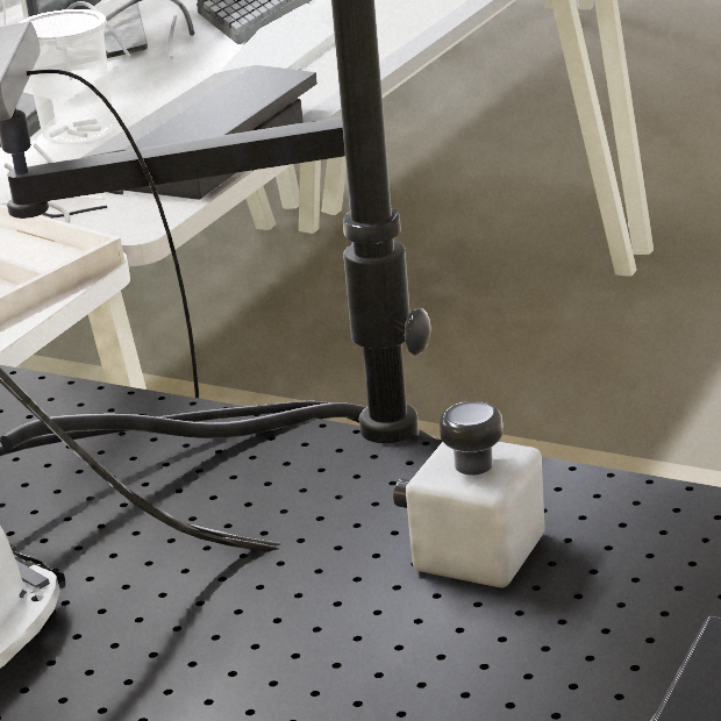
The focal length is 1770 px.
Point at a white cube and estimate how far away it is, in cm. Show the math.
Pixel: (492, 506)
Endpoints: (427, 573), (512, 444)
Size in pixels = √((512 − 427)² + (573 − 444)²) = 154 px
True size ≈ 10.5 cm
Distance = focal length × true size / size in pixels = 1770 × 10.5 / 154 = 120.7 cm
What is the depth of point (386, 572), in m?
1.215
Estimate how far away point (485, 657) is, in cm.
112.6
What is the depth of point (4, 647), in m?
1.130
